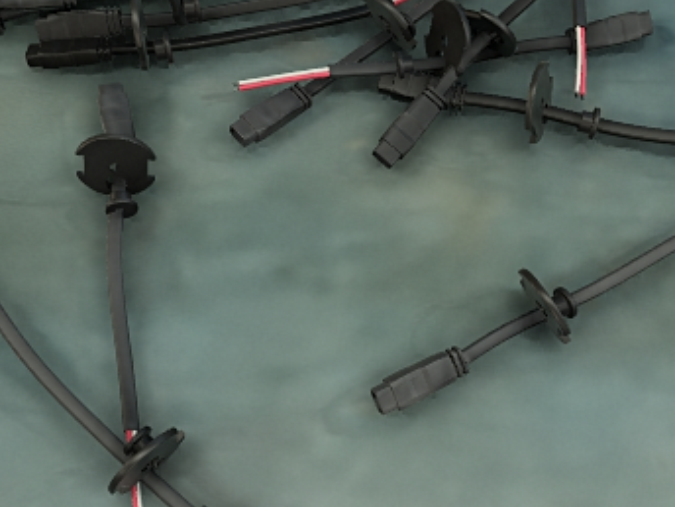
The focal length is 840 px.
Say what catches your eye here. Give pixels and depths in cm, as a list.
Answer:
- black cable (448, 372): 23.3 cm

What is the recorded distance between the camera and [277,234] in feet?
0.85

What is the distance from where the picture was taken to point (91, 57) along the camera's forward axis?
10.89 inches

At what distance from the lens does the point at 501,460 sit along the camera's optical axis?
0.23 m

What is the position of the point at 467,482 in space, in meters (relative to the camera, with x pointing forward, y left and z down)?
(0.226, -0.036, 0.063)

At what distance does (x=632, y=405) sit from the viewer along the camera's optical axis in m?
0.24

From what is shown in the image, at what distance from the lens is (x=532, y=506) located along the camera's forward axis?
22.4 cm

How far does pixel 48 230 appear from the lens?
257mm

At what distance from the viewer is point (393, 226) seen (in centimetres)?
26.1

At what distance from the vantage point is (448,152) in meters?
0.27

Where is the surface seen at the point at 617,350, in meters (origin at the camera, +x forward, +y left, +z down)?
(0.246, -0.081, 0.029)

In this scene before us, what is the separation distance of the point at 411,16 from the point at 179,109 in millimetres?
84
